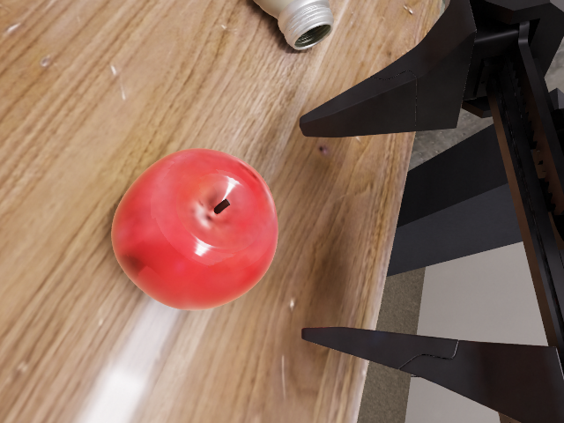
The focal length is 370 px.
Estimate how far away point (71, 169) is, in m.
0.196
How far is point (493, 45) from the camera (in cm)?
13.7
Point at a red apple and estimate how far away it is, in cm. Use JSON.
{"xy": [161, 233], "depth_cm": 13.7}
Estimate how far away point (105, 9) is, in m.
0.237
